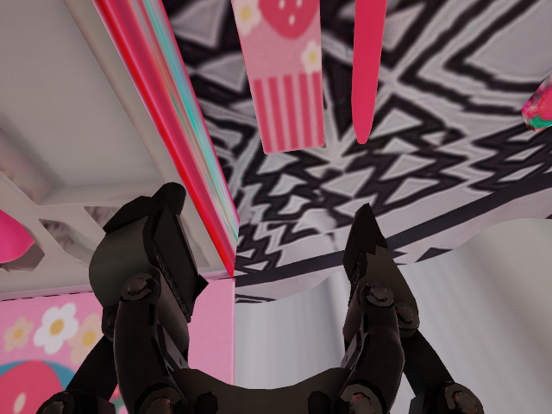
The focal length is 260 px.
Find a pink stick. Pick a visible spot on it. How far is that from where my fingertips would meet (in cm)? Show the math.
Where the fingertips would meet: pixel (271, 211), depth ~ 13.2 cm
Pink stick: pixel (360, 106), depth ~ 16.1 cm
Ahead = object depth - fingertip depth = 16.1 - 13.2 = 2.9 cm
Right of the fingertips ~ 5.5 cm
Down from the fingertips ~ -6.5 cm
Distance = sqrt(ahead**2 + right**2 + down**2) = sqrt(2.9**2 + 5.5**2 + (-6.5)**2) = 9.0 cm
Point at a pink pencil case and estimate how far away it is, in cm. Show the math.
Location: (290, 110)
Edge pixels: (247, 77), (322, 74)
Apparent size = sqrt((322 - 247)**2 + (77 - 74)**2) = 75 px
Physical size ~ 4.2 cm
Depth = focal length * physical size / apparent size = 260 * 4.2 / 75 = 14.6 cm
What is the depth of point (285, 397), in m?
0.06
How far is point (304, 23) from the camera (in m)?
0.13
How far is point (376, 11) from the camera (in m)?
0.13
